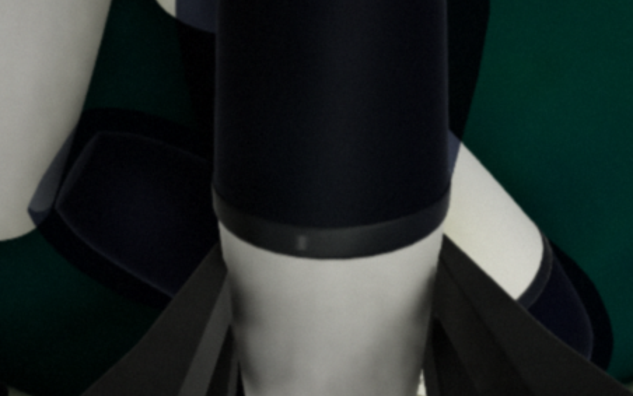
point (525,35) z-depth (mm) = 139
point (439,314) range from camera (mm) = 85
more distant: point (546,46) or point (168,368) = point (546,46)
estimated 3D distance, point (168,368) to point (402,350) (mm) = 39
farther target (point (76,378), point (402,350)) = point (76,378)
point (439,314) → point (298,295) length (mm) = 23
